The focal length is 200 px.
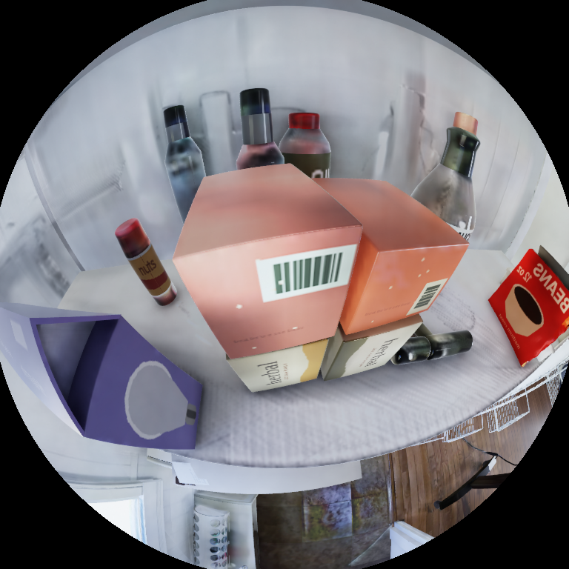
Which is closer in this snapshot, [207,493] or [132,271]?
[132,271]

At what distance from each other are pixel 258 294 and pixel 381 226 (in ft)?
0.225

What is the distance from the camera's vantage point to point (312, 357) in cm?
13.9

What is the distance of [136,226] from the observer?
176 millimetres

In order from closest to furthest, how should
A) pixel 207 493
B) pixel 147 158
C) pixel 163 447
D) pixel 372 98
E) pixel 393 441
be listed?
pixel 163 447 < pixel 393 441 < pixel 372 98 < pixel 147 158 < pixel 207 493

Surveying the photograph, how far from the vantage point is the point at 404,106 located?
0.508 feet

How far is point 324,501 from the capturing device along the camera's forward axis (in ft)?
2.283

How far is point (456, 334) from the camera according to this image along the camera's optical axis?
17.3 cm

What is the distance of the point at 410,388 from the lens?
16.5cm

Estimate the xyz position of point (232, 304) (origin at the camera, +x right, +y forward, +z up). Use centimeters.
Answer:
(-2.1, 7.8, -0.8)

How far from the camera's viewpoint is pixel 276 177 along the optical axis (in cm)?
10.6

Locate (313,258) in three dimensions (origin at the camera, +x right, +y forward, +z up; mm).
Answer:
(10, 71, 9)

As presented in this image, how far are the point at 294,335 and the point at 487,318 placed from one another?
0.331 meters

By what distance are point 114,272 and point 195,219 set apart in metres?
0.389

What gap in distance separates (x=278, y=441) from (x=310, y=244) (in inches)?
6.77

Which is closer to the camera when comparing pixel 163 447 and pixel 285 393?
pixel 163 447

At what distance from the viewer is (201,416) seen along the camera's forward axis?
0.518ft
